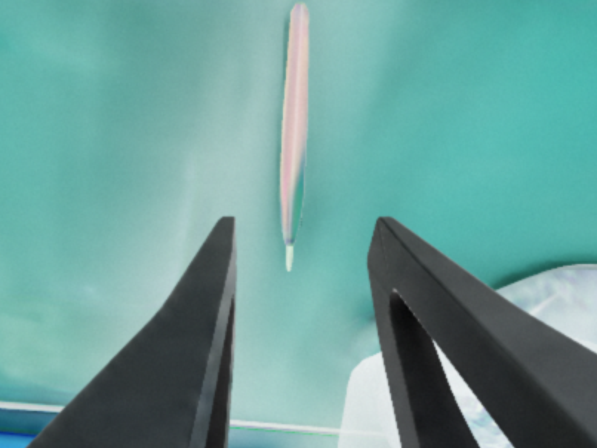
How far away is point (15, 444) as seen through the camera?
0.199 meters

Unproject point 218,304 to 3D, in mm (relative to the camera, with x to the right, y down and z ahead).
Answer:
(-11, 10, 52)

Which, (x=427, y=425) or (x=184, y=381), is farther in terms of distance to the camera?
(x=427, y=425)

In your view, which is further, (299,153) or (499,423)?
(299,153)

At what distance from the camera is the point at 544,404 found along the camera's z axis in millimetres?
43

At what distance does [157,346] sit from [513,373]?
38 mm

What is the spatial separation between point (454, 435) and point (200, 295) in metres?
0.049

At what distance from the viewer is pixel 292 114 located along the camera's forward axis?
89 millimetres

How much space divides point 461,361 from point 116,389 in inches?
1.68

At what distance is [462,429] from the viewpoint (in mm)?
74

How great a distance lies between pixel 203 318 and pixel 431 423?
4.6 centimetres

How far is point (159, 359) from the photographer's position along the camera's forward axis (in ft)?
0.137

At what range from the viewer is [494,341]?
0.050m

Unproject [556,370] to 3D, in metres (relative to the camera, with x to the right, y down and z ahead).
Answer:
(0.025, 0.014, 0.046)

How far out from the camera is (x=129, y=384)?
38mm

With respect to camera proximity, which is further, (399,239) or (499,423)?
(399,239)

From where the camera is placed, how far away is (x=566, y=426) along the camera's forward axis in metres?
0.041
